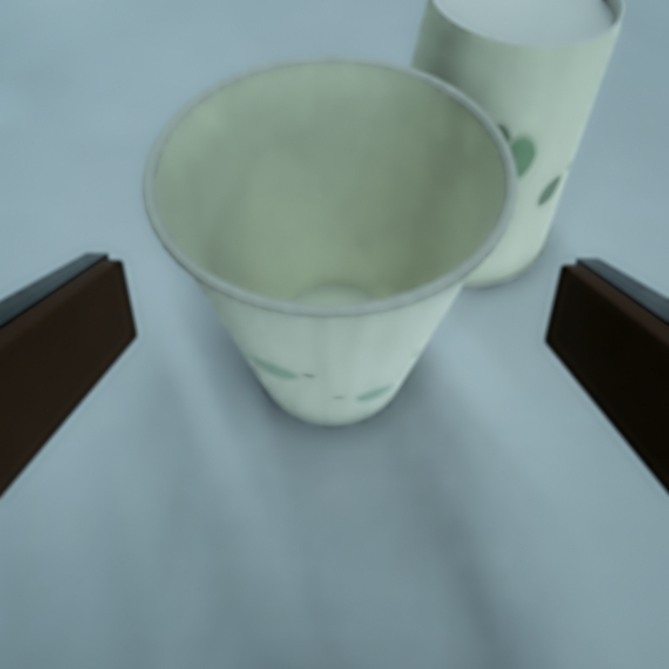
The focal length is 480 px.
The image puts the paper cup at (347, 209) at a depth of 14.8 centimetres.
From the look of it, the spot at pixel (535, 659) is 12.2 centimetres from the camera.
The estimated depth of the spot at pixel (596, 152) from the camera is 22.1 centimetres.
The depth of the spot at pixel (416, 533) is 13.8 centimetres.
The spot at pixel (253, 592) is at a depth of 13.0 centimetres.
The spot at pixel (512, 479) appears at a camera distance of 14.6 centimetres.
The spot at pixel (276, 376) sits 12.0 centimetres from the camera.
The camera sees the spot at pixel (390, 185) at a depth of 13.6 centimetres.
